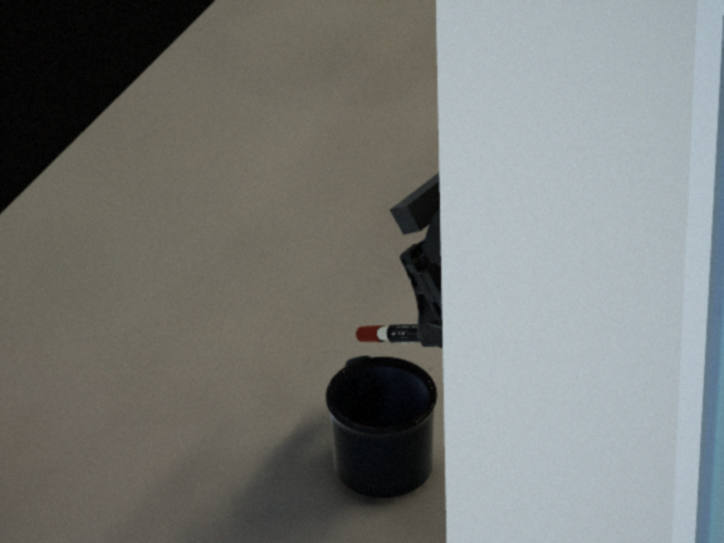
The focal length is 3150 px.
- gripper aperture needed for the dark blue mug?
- 0.10m
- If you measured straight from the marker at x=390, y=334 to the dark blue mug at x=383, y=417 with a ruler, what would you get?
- 0.17m
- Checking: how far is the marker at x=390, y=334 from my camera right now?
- 2.88m
